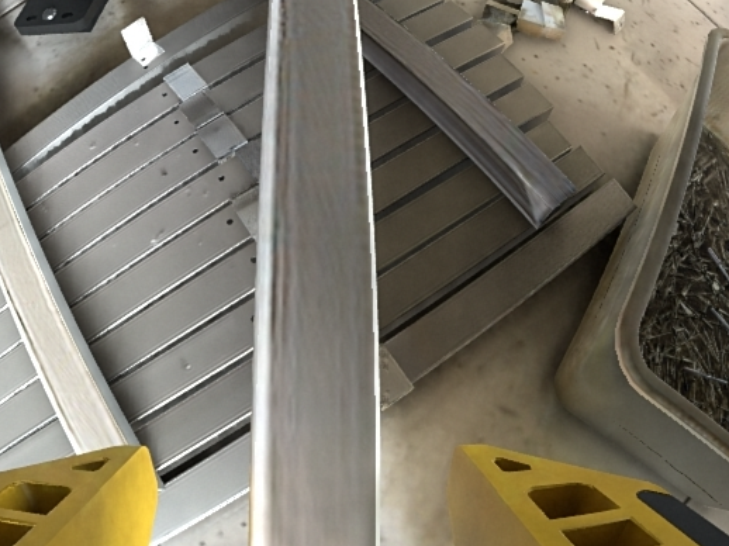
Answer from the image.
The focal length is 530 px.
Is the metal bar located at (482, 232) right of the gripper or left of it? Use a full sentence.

In this image, the metal bar located at (482, 232) sits on the gripper's right.

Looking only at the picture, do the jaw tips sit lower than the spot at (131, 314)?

Yes.

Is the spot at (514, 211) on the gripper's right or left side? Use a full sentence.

To bring the tool in line with the spot at (514, 211), nudge it right.

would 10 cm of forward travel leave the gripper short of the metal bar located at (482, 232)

Yes

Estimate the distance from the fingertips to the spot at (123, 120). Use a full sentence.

Measured from the fingertips, the spot at (123, 120) is 27.1 cm away.

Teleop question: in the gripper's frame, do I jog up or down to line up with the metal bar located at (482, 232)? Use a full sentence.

To aim directly at the metal bar located at (482, 232), the end effector must shift, in its own frame, down.

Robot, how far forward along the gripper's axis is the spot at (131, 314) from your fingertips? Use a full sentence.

Along the gripper's pointing direction, the spot at (131, 314) lies ahead of the fingertips by 15.8 cm.

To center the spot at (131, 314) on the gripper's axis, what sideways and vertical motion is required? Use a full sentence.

The alignment correction needed for the spot at (131, 314) in the gripper's own frame is 8.7 cm left and 5.6 cm down.

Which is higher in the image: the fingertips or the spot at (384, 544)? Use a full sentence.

The fingertips are higher in the image.

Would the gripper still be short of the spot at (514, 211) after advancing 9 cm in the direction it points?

Yes

